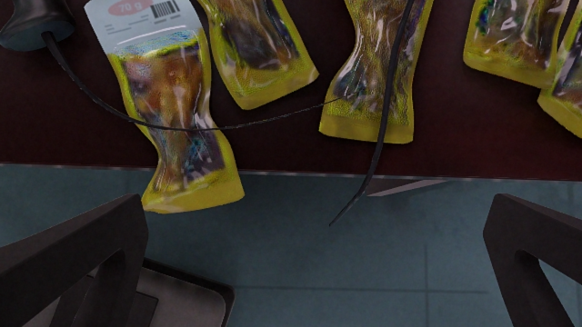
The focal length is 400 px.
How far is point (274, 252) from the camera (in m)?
1.053
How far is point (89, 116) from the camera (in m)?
0.312
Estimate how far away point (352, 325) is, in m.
1.029
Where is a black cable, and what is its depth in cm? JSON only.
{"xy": [408, 10], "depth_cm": 27.7}
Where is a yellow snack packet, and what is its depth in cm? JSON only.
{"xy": [280, 64], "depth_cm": 30.6}
